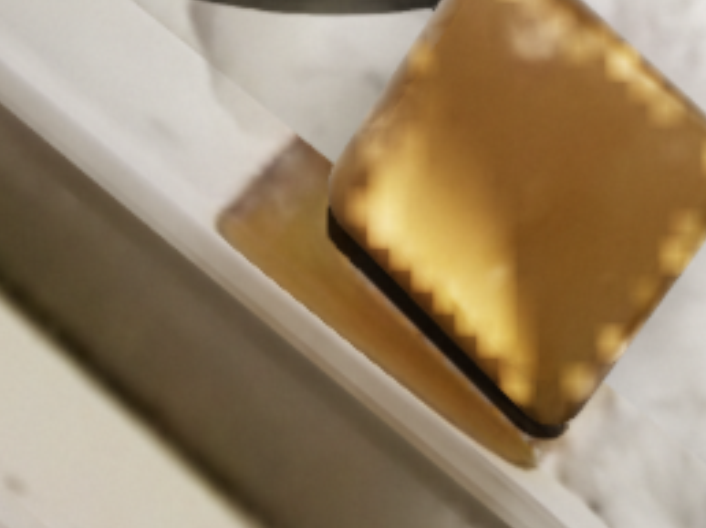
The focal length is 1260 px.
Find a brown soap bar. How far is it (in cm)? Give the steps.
Position in the image: (592, 181)
Edges: (399, 65), (660, 303)
Apparent size = √((660 − 399)² + (303 − 65)²) = 353 px
Real size ≈ 4.3 cm
Distance from the camera = focal length × real size / apparent size = 1260 × 4.3 / 353 = 15.3 cm
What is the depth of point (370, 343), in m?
0.153
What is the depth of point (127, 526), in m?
0.109
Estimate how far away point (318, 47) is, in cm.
16.6
